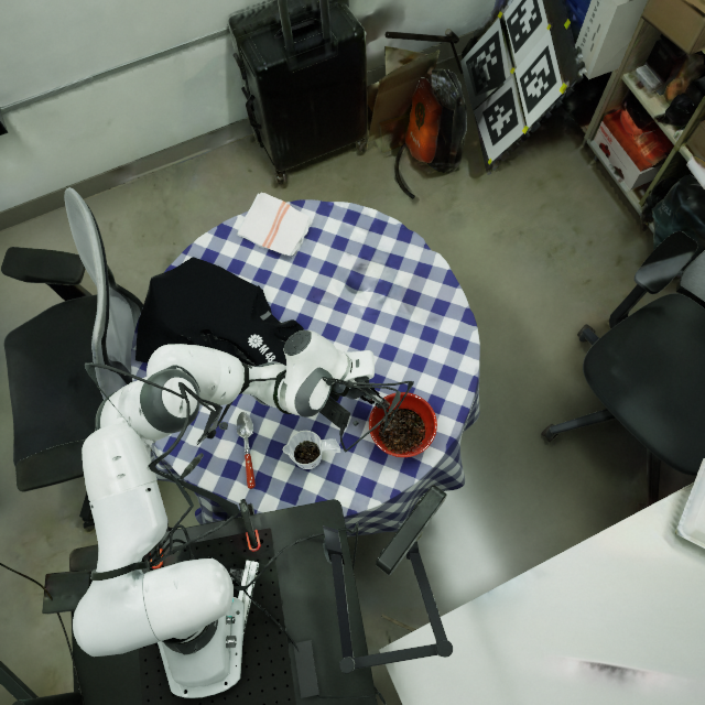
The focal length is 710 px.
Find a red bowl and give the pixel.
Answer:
[410, 399]

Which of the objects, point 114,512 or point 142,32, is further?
point 142,32

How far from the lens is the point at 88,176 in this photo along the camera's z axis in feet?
9.456

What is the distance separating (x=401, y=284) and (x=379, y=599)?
1.070 m

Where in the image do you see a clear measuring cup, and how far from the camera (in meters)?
(297, 436), 1.725 meters

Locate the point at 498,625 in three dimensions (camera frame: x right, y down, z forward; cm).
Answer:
(32.9, 61.4, 160.9)

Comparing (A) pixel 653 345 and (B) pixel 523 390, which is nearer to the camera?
(A) pixel 653 345

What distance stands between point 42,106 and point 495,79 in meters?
1.745

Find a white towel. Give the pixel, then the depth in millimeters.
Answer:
[260, 224], 2003 millimeters

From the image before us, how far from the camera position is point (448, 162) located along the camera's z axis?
286.3cm

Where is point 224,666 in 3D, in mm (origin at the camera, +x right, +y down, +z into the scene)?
(-247, 606, 1377)

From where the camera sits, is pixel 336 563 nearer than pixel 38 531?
Yes

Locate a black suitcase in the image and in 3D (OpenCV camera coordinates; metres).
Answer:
(318,45), at (-0.113, -1.033, 2.406)

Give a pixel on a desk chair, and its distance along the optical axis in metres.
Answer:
(654, 355), 2.132 metres

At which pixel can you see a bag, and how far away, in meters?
[431, 97], 2.648 meters

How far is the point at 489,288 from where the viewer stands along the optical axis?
275.6 cm

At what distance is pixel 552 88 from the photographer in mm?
2602

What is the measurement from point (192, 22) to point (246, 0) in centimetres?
20.2

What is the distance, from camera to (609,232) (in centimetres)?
283.1

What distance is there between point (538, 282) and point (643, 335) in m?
0.658

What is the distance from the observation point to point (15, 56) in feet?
7.481

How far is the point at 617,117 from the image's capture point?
9.024 feet

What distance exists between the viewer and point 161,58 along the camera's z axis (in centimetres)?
254.3
